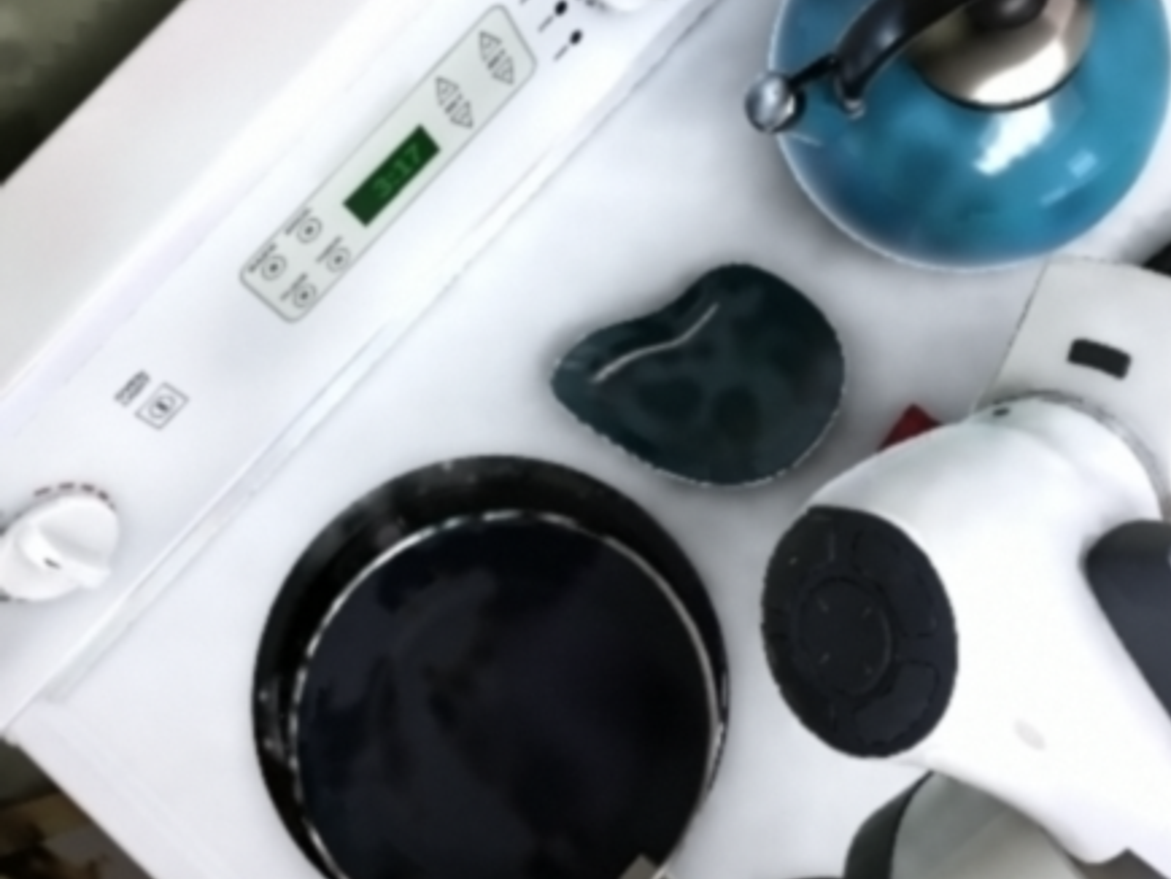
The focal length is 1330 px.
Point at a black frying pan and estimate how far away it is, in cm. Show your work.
Location: (532, 764)
Opposite edges: (289, 726), (717, 726)
Size in the image = 717 - 289 = 428 px
True size ≈ 20.9 cm
Depth = focal length · true size / size in the image = 1330 · 20.9 / 428 = 64.9 cm
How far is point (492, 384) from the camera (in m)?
0.712
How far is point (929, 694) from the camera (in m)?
0.346
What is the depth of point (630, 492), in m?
0.704
